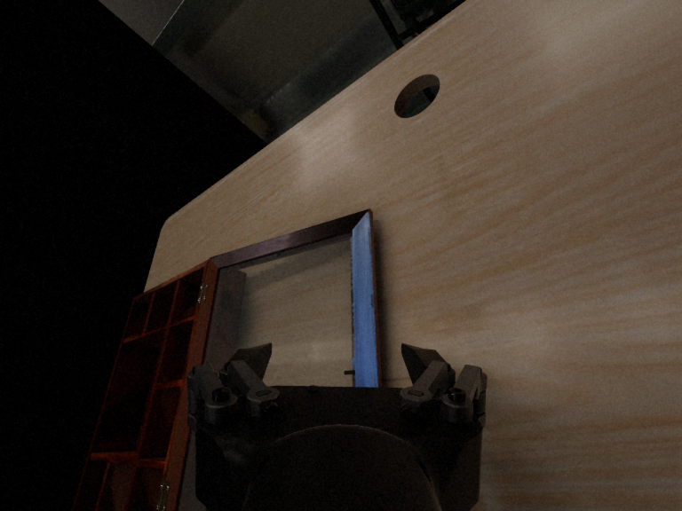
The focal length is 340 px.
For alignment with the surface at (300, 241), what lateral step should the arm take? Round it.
left 0.03 meters
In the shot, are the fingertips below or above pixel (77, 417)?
above
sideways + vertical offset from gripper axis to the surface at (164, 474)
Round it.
left 0.14 meters, then down 0.13 meters
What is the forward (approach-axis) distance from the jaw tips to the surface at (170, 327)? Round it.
0.15 meters
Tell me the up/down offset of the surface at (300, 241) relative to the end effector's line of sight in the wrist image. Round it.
up 0.07 meters
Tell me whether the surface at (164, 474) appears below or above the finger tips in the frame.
below
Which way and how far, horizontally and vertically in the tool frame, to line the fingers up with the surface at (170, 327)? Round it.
left 0.18 meters, then down 0.03 meters
